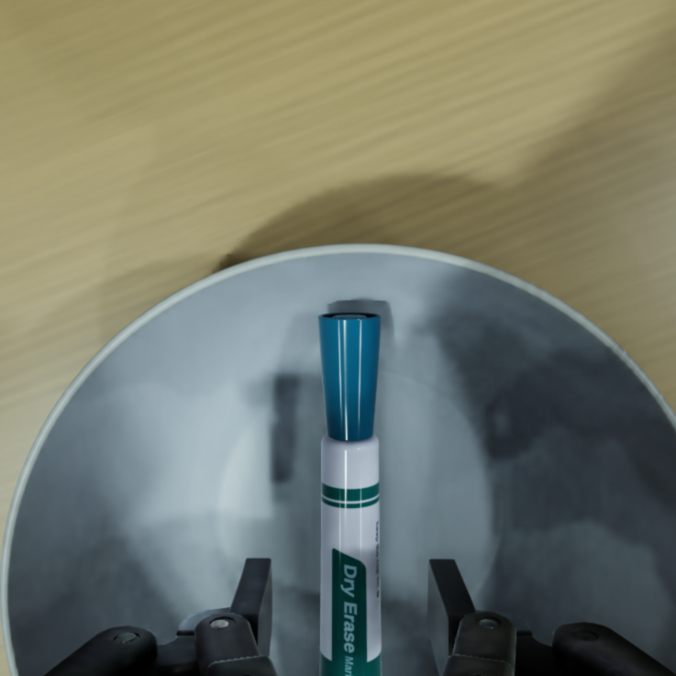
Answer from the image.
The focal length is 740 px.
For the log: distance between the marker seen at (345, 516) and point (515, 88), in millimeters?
138mm
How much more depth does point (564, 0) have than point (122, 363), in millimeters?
42mm
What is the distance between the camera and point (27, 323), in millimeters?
233mm
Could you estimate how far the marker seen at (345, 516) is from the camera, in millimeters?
205mm
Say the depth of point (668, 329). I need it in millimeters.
234mm
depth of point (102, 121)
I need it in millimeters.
227mm
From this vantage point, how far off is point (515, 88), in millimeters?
226mm
